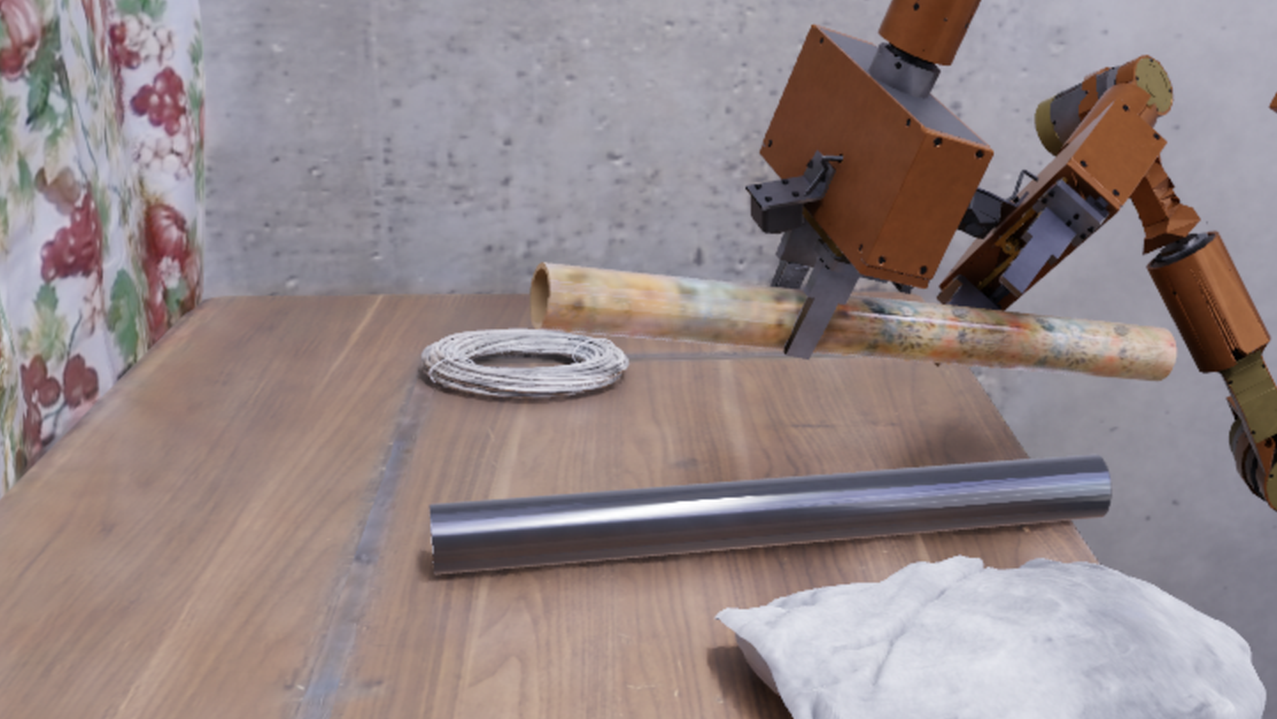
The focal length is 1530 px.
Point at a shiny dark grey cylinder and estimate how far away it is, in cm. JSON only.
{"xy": [629, 510], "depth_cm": 96.1}
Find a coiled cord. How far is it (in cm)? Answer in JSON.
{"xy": [475, 378], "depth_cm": 126.9}
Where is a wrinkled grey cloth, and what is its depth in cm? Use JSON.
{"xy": [861, 696], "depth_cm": 74.7}
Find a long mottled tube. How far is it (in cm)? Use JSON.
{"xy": [998, 330], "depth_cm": 93.7}
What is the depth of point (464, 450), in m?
1.16
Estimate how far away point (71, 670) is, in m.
0.84
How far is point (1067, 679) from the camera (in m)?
0.74
